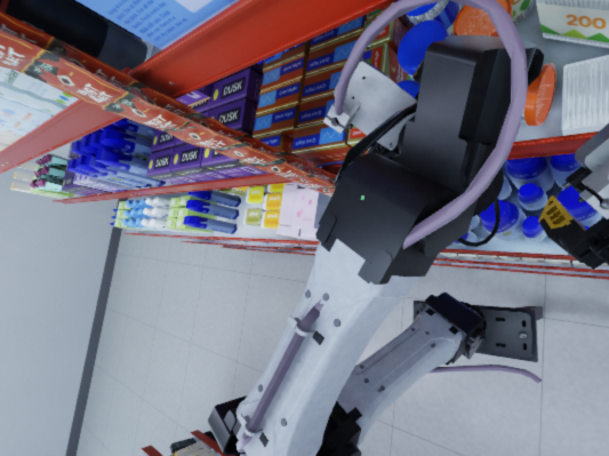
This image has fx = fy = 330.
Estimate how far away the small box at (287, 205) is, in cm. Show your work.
Real size ~ 11.4 cm
Edge pixels: (281, 223), (295, 184)
Size in pixels = sqrt((295 - 281)**2 + (223 - 184)**2) = 41 px
Distance from the camera = focal length * real size / size in pixels = 330 * 11.4 / 41 = 91.8 cm
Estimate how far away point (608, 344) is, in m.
1.168
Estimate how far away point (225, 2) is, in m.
0.248
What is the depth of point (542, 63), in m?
0.220
